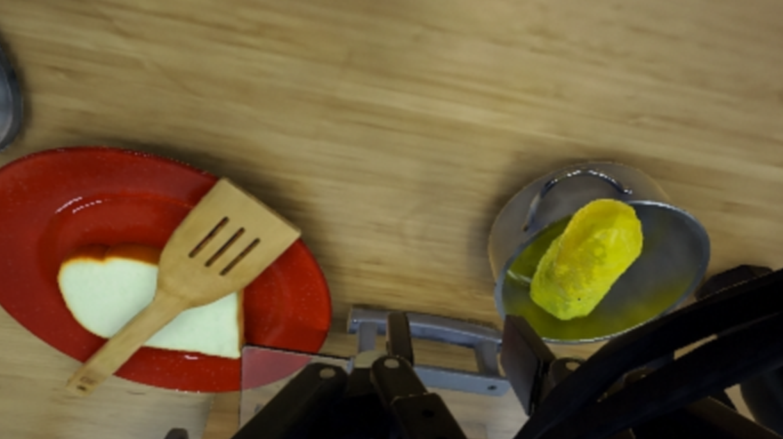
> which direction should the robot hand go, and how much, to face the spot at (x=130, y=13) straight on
0.154 m left / 0.131 m up.
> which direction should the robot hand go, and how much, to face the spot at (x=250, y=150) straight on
0.109 m left / 0.063 m up.
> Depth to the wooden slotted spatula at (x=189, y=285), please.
Around 0.310 m.
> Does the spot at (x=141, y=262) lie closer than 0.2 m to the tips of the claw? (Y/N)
N.
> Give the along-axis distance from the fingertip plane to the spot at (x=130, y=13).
Around 0.091 m.
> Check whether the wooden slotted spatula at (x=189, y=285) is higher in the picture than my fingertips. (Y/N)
Y.
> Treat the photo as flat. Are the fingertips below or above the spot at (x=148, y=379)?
Above.
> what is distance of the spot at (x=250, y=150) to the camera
Around 0.272 m.
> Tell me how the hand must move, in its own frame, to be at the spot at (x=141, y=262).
0.196 m left / 0.014 m down / 0.135 m forward.
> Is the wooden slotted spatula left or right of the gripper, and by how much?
0.162 m left.
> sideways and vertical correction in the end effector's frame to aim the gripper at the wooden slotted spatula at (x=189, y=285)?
0.162 m left / 0.029 m down.
